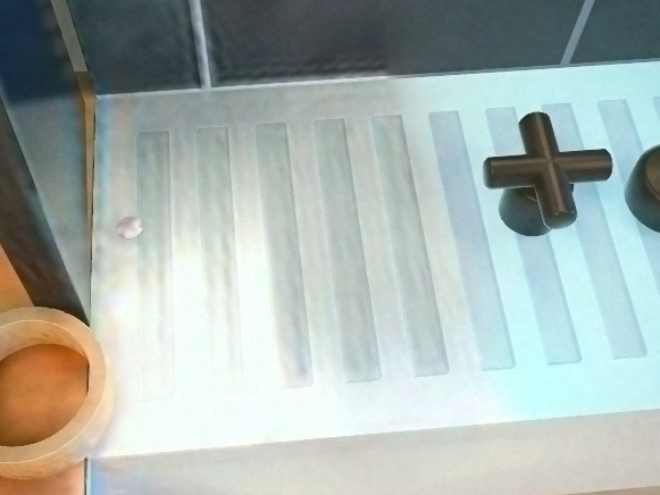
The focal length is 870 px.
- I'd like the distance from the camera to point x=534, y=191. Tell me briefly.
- Point x=534, y=191 lies at roughly 24.0 cm from the camera.
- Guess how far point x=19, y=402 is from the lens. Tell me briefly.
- Measured from the camera, point x=19, y=402 is 22.4 cm away.
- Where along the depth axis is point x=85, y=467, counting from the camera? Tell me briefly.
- From the lens, point x=85, y=467 is about 21.7 cm away.
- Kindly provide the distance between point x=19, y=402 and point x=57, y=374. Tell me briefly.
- The segment joining point x=19, y=402 and point x=57, y=374 has a length of 1.2 cm.
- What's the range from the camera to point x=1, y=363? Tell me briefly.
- From the viewpoint of this photo, point x=1, y=363 is 22.9 cm away.
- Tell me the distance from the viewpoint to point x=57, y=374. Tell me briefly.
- Point x=57, y=374 sits 22.8 cm from the camera.
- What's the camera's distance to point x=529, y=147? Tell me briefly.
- Relative to the camera, point x=529, y=147 sits at a depth of 24.0 cm.
